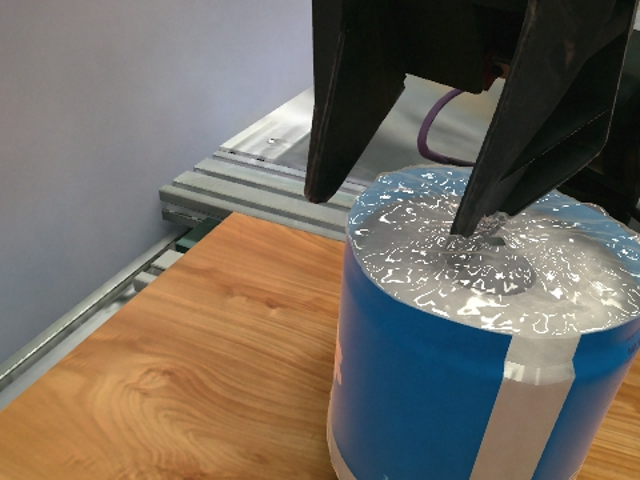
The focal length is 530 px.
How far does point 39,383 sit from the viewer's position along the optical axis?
0.274 meters

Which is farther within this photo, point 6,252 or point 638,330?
point 6,252

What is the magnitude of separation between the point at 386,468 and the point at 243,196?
0.286m

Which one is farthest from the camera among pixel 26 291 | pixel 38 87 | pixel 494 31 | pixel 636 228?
pixel 636 228

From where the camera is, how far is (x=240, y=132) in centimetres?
54.0

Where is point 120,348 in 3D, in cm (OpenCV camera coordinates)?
(-10.9, 5.9, 29.5)

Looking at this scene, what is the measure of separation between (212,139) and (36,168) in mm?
191

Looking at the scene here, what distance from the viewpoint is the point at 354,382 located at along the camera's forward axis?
0.638 feet

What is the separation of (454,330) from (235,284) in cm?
21.5

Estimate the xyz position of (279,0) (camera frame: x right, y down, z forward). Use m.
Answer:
(-0.041, -0.245, 0.546)

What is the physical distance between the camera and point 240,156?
50.2cm

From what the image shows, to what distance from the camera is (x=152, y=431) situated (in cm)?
25.3

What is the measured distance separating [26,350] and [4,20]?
198 millimetres

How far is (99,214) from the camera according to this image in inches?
15.33

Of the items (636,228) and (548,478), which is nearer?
(548,478)

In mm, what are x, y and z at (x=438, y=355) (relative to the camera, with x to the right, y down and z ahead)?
(35, 34, 157)

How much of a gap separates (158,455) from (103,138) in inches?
8.89

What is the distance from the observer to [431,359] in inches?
6.22

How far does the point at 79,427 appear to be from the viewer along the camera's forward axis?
0.253 meters

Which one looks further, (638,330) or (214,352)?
(214,352)

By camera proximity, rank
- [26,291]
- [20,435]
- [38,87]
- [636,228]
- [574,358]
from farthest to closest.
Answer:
[636,228] → [26,291] → [38,87] → [20,435] → [574,358]

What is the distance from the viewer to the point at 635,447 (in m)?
0.254

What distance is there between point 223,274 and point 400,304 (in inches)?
8.44
